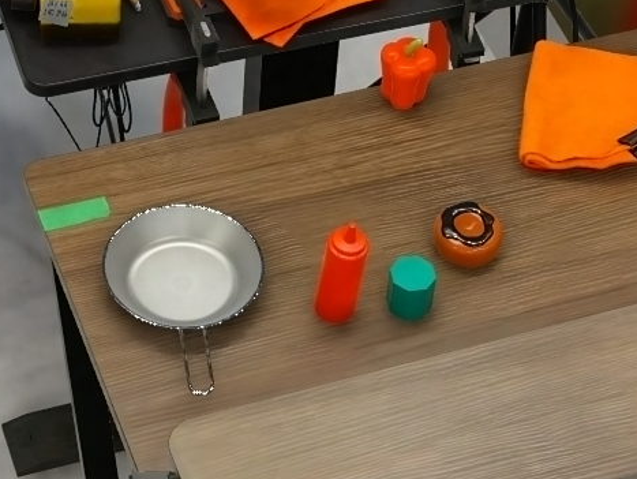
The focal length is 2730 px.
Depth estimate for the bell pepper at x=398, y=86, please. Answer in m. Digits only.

2.45

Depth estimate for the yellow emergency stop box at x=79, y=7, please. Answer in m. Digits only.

2.47

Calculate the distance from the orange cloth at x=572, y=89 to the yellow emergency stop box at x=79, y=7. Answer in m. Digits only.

0.45

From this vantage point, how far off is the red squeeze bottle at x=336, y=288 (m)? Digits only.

2.28

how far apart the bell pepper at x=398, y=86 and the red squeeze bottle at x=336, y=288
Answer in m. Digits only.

0.25

